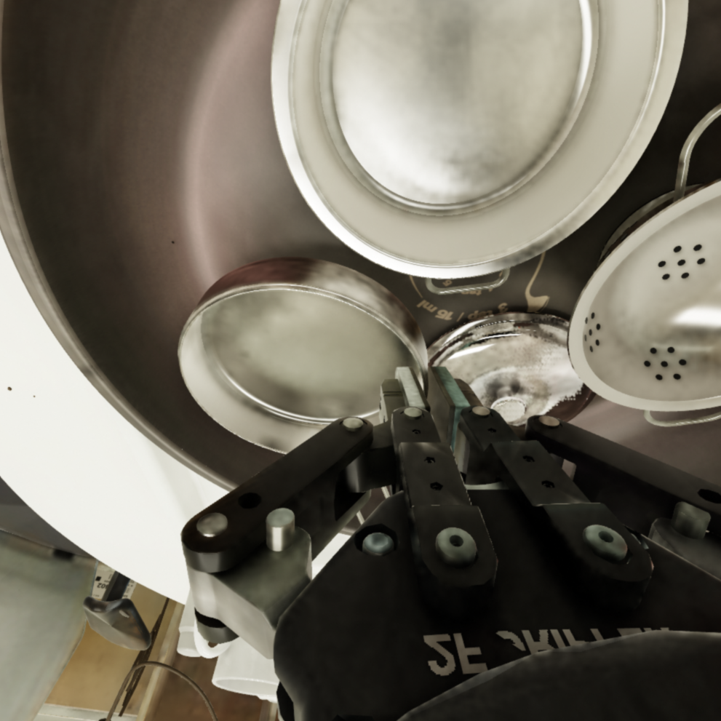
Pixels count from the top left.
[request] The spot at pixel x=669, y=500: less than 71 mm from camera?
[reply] no
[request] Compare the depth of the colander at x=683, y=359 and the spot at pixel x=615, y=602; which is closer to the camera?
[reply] the spot at pixel x=615, y=602
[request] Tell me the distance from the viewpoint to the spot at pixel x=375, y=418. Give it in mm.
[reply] 201 mm
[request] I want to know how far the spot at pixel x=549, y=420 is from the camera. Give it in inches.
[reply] 4.7 in
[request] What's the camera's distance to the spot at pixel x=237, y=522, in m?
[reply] 0.083 m
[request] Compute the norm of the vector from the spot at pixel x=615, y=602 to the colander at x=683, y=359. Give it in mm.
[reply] 151 mm
